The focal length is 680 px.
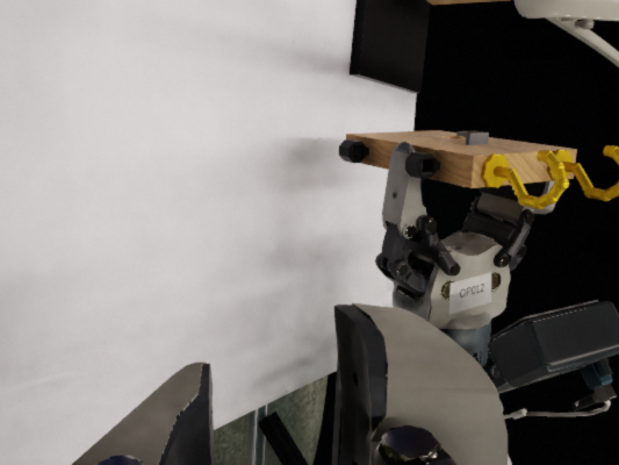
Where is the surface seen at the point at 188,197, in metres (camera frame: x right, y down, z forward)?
(-0.076, -0.022, 0.430)

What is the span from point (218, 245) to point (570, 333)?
0.743 ft

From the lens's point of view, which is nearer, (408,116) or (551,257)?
(408,116)

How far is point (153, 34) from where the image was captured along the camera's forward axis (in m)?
0.389

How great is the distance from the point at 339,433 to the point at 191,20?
33.9cm

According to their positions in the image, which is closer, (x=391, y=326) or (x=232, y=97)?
(x=391, y=326)

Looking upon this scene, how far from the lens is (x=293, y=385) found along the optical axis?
0.563 meters

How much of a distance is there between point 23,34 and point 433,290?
0.882ft

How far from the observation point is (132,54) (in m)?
0.379

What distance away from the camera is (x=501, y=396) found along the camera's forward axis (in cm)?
158.2

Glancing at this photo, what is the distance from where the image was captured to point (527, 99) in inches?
58.59

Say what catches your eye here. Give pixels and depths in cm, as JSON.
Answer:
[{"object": "wooden board", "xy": [465, 147], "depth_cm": 41.0}, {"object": "cup hook", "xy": [501, 170], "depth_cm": 37.2}]

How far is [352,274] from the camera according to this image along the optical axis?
0.616 m

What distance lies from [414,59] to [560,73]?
930 mm

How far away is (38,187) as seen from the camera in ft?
1.116

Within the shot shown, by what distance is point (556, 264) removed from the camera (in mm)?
1472

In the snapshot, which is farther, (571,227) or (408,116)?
(571,227)

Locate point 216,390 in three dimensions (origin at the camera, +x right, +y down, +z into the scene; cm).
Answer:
(-6.5, 11.1, 48.0)
